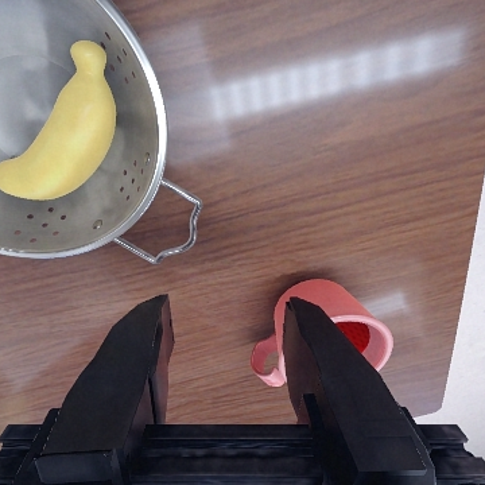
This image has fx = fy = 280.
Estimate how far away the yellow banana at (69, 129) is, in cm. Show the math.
True size ≈ 5.7 cm
Edge pixels: (26, 198), (104, 76)
Size in pixels = √((104 - 26)² + (198 - 76)²) = 145 px
Depth = focal length · true size / size in pixels = 280 · 5.7 / 145 = 11.0 cm
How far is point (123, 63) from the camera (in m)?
0.10
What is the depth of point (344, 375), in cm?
6.3
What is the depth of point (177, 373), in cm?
21.1
